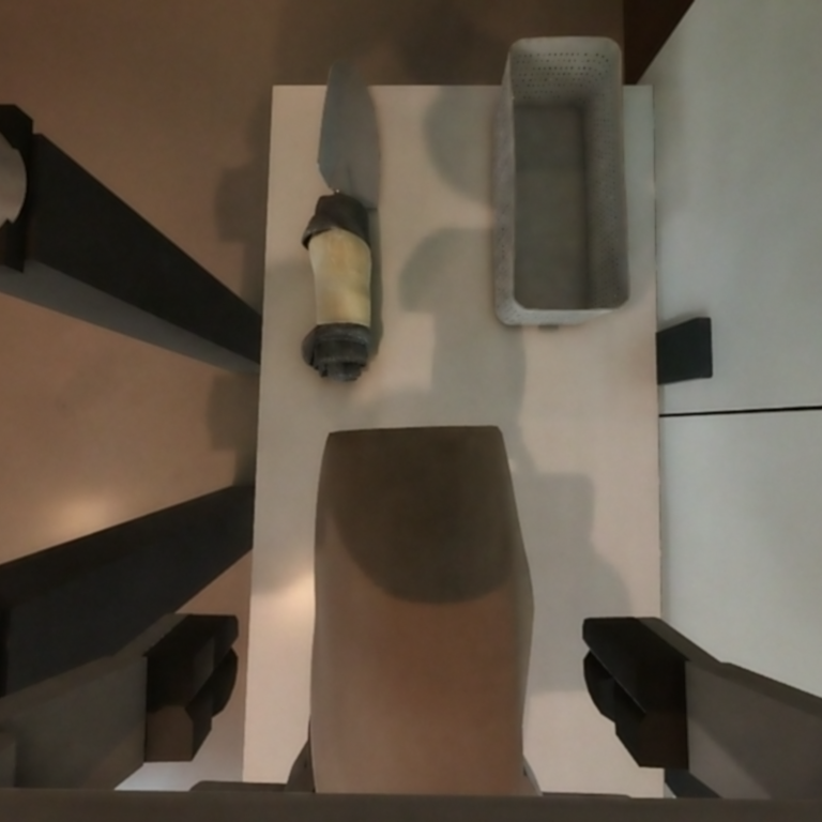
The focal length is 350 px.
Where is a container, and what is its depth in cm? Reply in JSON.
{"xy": [577, 192], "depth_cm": 35.6}
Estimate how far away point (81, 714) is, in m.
0.053
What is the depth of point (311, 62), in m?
1.178
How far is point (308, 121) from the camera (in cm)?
37.0
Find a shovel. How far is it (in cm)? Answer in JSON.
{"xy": [353, 107], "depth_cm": 34.9}
